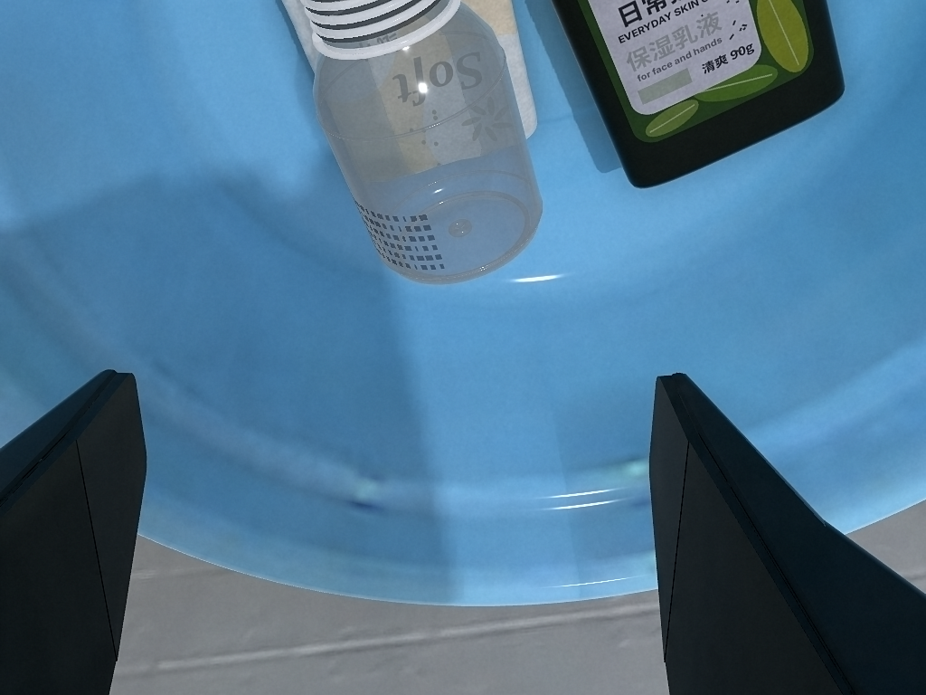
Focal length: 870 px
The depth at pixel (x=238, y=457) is 8.1 in.
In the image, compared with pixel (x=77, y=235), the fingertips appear lower.
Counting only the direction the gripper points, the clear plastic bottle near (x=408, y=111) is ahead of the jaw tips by 3.7 in.
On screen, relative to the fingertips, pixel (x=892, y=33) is higher.
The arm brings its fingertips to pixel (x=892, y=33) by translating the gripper 4.6 in right, 1.4 in up and 6.0 in forward.
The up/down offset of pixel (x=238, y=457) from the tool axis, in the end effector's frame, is 2.2 in down.
